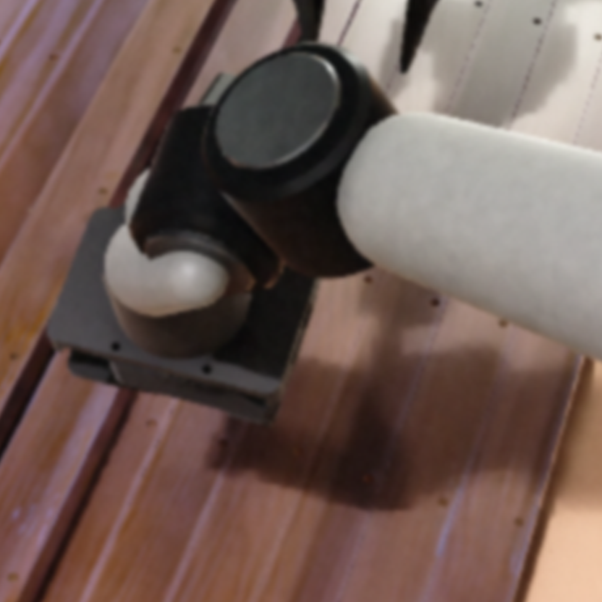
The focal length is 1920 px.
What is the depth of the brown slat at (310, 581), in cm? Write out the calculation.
Physical size ≈ 4.0 cm
Edges: (267, 565), (342, 594)
Apparent size = sqrt((342 - 267)^2 + (594 - 565)^2) = 80 px
Depth = focal length * physical size / apparent size = 1920 * 4.0 / 80 = 96.0 cm
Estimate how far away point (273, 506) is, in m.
0.970
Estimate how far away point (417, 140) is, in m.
0.607
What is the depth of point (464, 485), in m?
0.981
